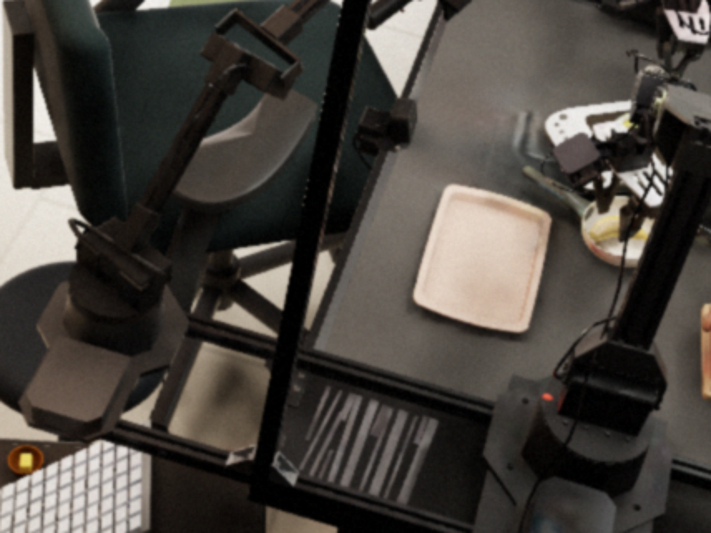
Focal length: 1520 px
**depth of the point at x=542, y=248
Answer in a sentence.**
In this image, the depth of the point at x=542, y=248 is roughly 1.90 metres.

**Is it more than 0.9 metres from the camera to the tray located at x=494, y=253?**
Yes

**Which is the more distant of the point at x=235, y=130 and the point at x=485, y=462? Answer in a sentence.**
Checking the point at x=235, y=130 against the point at x=485, y=462, the farther from the camera turns out to be the point at x=235, y=130.

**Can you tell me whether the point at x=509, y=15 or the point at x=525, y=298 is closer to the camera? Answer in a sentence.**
The point at x=509, y=15 and the point at x=525, y=298 differ in depth, and the closer of them is the point at x=525, y=298.

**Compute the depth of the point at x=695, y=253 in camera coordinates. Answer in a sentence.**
The range from the camera to the point at x=695, y=253 is 1.96 metres.

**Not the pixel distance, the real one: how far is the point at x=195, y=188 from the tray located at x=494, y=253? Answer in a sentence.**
The distance of the point at x=195, y=188 from the tray located at x=494, y=253 is about 0.42 metres.

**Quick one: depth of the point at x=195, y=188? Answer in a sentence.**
The distance between the lens and the point at x=195, y=188 is 2.03 metres.

